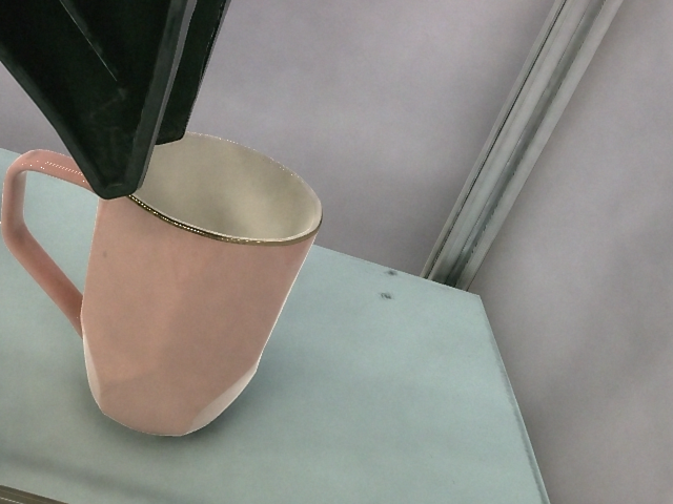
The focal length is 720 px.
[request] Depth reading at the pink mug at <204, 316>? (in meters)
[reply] 0.26 meters
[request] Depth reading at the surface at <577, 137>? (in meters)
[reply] 0.44 meters
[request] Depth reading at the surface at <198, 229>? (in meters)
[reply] 0.24 meters
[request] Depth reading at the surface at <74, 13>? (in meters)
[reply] 0.17 meters
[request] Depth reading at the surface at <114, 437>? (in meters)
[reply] 0.30 meters
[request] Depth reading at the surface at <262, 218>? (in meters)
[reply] 0.32 meters
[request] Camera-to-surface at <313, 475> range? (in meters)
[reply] 0.32 meters
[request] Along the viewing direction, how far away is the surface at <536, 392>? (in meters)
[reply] 0.40 meters
